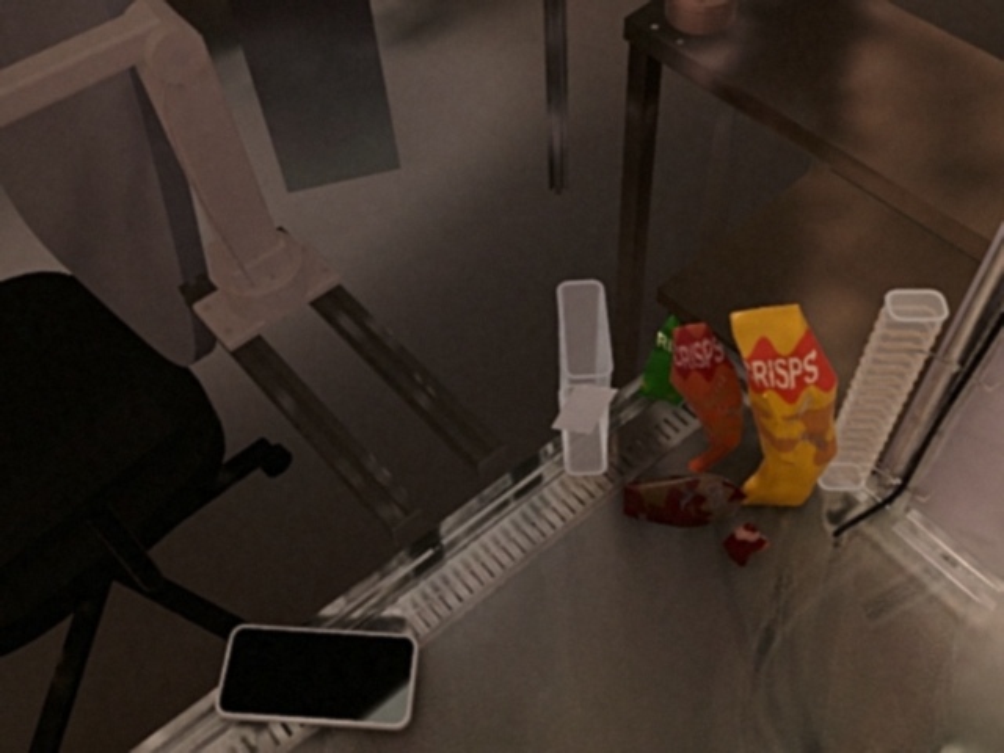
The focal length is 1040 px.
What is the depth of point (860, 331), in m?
0.988
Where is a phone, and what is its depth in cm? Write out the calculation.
Pixel: (333, 670)
Endpoints: (222, 670), (415, 683)
Apparent span = √((415 − 222)² + (683 − 670)²) = 193 px
Real span ≈ 15.2 cm
Distance = focal length × real span / apparent span = 1040 × 15.2 / 193 = 81.9 cm
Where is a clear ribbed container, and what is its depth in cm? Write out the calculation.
Pixel: (882, 403)
Endpoints: (855, 377), (904, 401)
Apparent span = √((904 − 855)² + (401 − 377)²) = 55 px
Real span ≈ 4.3 cm
Distance = focal length × real span / apparent span = 1040 × 4.3 / 55 = 81.3 cm
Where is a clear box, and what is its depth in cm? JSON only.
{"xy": [578, 394], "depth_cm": 80.9}
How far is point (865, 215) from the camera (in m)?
1.071
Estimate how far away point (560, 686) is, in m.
0.812
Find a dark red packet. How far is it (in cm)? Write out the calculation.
Pixel: (664, 505)
Endpoints: (624, 501), (743, 501)
Apparent span = 743 − 624 = 119 px
Real span ≈ 9.7 cm
Distance = focal length × real span / apparent span = 1040 × 9.7 / 119 = 84.8 cm
